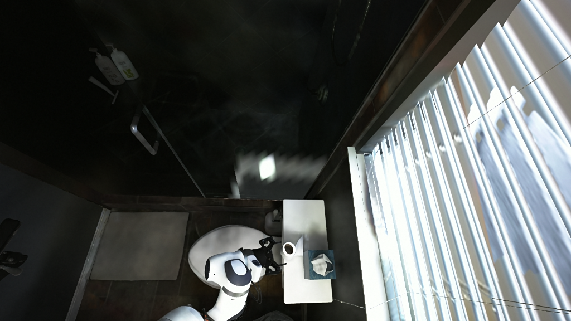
Query: Please report the distance between the lens and the white tissue roll near <291, 247>.
Result: 1028 mm
Query: What's the z-distance of the spot at <334, 295> from the camera?
Result: 1071 mm
Query: Identify whichever of the white tissue sheet near <322, 265> and the bath mat near <158, 253> lies farther from the camera.
Result: The bath mat
Query: How far apart, point to point, are the white tissue roll near <291, 247> and the white tissue sheet near <322, 265>?
Result: 163 mm
Query: Depth check: is the spot at <160, 259> in front of the spot at <360, 251> from the camera's point of view?
Result: No
Query: Please tell me the depth of the spot at <43, 266> as seen from the camera.
Result: 1289 mm
